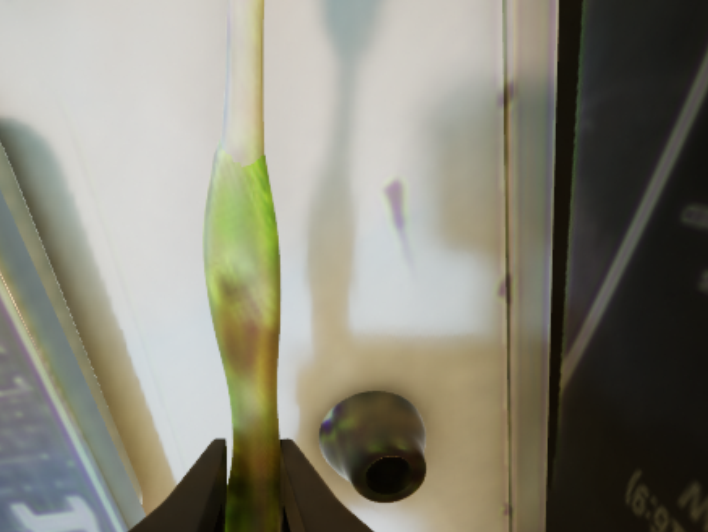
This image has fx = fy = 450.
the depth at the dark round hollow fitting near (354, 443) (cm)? 15.3 cm
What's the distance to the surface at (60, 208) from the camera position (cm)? 12.3 cm
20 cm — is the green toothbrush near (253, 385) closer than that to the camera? Yes
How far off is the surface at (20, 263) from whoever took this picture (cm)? 10.4 cm
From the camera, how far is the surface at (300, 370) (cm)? 15.8 cm
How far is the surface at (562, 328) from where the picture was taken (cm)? 30.2 cm
